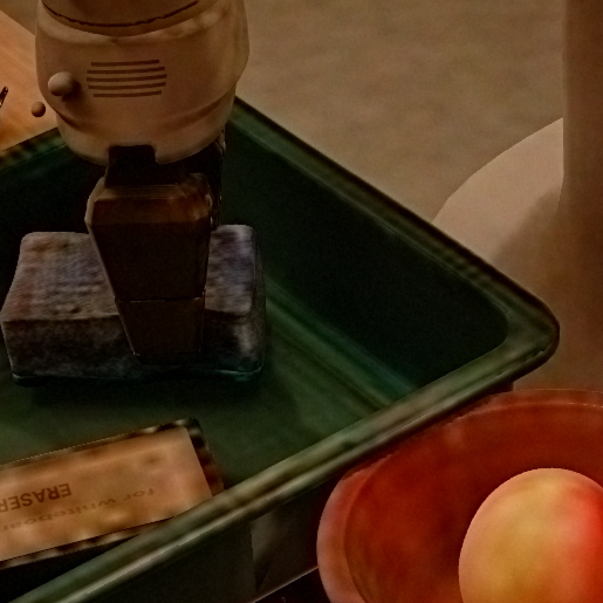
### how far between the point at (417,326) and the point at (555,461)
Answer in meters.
0.121

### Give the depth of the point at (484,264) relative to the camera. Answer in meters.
1.023

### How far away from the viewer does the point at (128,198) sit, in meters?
1.008

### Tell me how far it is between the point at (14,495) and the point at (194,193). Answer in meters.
0.142

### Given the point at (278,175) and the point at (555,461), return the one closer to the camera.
point at (555,461)

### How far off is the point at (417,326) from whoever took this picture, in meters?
1.060

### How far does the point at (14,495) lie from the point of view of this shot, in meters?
0.991

